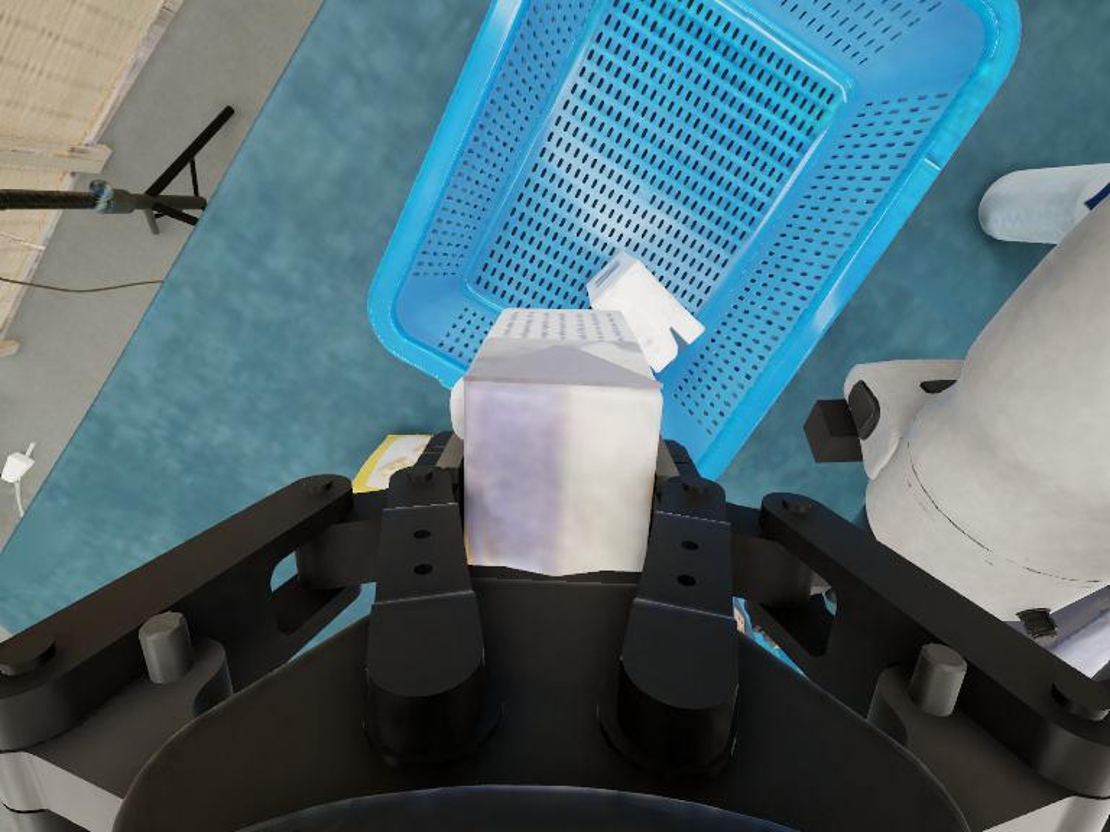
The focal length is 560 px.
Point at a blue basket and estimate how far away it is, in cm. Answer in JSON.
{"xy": [422, 317], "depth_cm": 39.9}
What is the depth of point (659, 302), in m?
0.357
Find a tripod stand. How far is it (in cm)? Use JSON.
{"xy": [103, 195], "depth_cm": 79.5}
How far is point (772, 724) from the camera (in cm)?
6.2
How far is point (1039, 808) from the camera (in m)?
0.061
